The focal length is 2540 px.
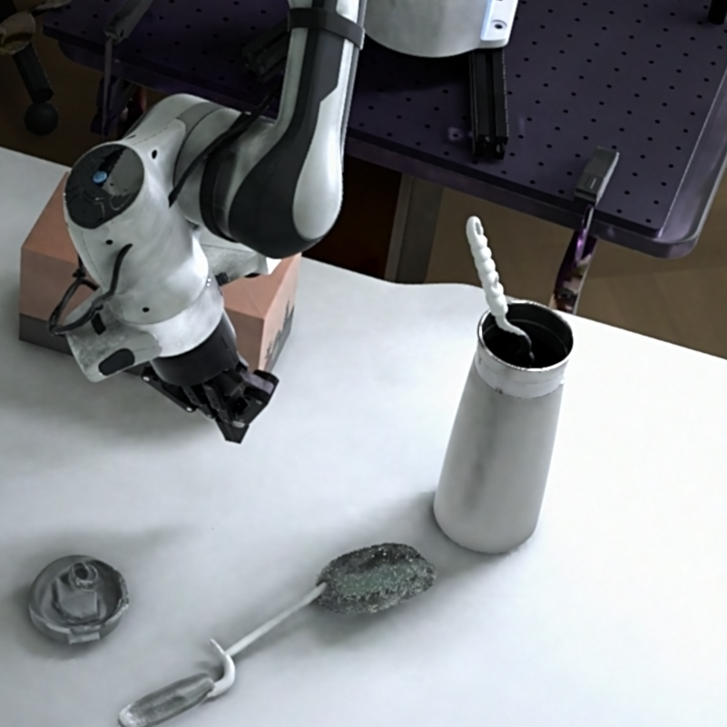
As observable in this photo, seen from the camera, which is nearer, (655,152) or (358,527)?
(358,527)

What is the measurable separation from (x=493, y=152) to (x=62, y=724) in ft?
2.520

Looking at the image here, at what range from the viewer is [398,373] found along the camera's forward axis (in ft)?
7.965

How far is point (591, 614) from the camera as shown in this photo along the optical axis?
2.246 m

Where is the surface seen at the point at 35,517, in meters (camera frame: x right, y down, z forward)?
(-0.291, 0.137, 2.250)

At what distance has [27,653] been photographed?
214.4cm

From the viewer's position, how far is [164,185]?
6.487ft

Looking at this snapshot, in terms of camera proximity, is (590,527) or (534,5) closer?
(590,527)

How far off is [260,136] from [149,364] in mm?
293

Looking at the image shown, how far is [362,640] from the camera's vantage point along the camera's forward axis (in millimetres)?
2196

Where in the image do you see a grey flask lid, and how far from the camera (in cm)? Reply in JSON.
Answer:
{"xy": [97, 607], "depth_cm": 217.0}

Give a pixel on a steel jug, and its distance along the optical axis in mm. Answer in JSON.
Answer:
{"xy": [489, 512], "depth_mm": 2243}

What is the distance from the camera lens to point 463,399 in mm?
2201

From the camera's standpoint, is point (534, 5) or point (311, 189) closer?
point (311, 189)

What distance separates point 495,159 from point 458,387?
252mm

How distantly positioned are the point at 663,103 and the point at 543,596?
2.039 ft

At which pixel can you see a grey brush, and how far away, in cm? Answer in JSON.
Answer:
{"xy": [399, 567], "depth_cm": 218.7}

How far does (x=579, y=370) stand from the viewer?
8.067 feet

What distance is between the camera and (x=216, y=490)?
2.297 metres

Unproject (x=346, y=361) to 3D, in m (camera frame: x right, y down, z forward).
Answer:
(-0.016, -0.002, 2.430)
